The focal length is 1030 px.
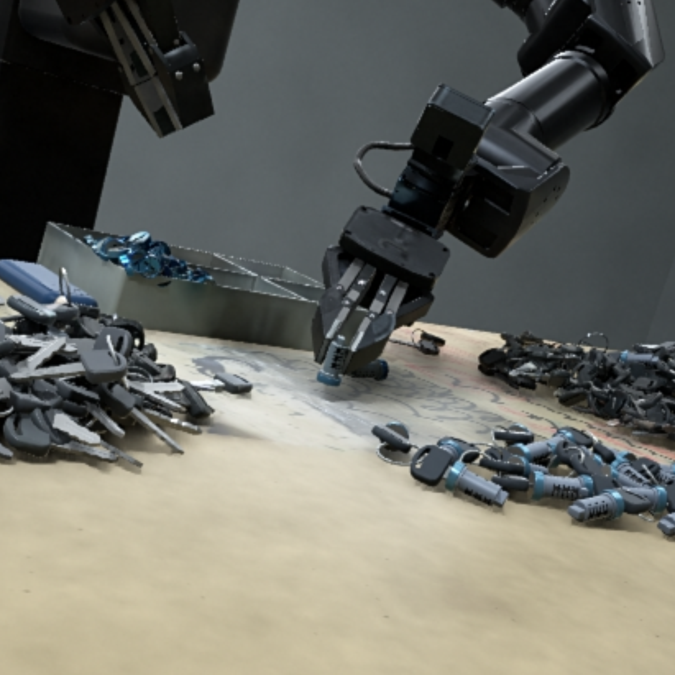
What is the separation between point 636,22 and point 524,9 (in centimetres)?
14.0

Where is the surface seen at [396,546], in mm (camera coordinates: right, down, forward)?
(27, 95, 466)

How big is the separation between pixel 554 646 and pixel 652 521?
0.235 metres

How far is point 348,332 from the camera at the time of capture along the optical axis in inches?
34.39

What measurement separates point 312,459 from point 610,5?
2.156 feet

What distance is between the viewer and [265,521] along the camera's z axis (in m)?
0.452

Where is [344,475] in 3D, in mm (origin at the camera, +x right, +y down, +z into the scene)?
(4, 74, 549)

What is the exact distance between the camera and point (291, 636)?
35.2 centimetres

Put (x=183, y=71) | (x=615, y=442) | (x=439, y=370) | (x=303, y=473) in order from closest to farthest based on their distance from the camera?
(x=303, y=473) < (x=183, y=71) < (x=615, y=442) < (x=439, y=370)

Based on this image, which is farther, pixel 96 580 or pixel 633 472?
pixel 633 472

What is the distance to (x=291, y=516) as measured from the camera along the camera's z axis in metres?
0.467

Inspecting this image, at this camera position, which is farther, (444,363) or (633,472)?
(444,363)

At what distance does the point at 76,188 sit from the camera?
120.4 centimetres

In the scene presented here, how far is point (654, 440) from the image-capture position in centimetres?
88.8

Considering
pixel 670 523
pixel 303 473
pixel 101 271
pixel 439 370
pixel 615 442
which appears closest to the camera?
pixel 303 473

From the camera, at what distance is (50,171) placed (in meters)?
1.178

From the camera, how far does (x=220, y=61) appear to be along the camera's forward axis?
1.061m

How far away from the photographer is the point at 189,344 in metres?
0.764

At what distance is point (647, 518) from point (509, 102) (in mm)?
444

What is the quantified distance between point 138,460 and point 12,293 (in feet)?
1.103

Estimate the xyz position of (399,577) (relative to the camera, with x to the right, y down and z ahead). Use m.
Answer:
(0.026, 0.101, 0.431)

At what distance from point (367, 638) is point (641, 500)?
0.285 meters

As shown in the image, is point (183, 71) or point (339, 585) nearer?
point (339, 585)
